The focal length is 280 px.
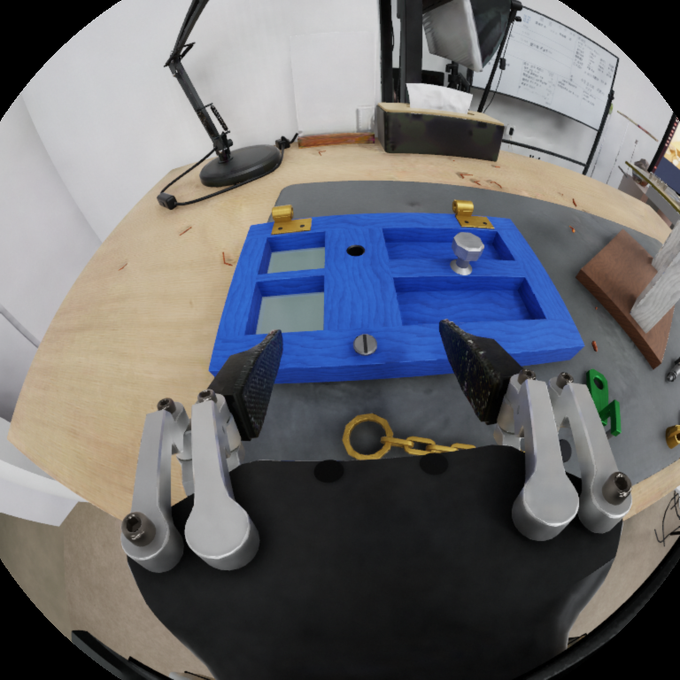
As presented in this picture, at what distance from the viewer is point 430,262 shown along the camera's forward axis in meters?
0.203

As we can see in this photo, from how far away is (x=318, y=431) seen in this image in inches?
6.61

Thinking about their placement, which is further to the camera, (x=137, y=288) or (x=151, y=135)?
(x=151, y=135)

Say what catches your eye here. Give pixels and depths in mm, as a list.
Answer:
- tissue box [474,143]: 378 mm
- chain [373,417]: 165 mm

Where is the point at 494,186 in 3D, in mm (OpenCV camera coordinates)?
(240, -239, 341)

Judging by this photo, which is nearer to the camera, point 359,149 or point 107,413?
point 107,413

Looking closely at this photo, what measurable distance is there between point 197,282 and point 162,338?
0.070 m

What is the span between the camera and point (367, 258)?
0.209 m

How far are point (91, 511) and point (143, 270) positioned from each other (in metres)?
1.240

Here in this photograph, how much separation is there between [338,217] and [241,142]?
449mm

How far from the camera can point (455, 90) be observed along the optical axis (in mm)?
342

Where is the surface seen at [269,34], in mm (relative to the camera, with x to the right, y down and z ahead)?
(-128, -557, 272)

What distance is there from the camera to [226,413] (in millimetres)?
73

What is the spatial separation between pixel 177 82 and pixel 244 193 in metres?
0.370

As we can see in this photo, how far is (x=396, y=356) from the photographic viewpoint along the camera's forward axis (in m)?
0.161

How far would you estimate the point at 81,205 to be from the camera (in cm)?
53.1

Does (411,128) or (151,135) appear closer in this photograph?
(411,128)

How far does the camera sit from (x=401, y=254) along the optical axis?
0.235 m
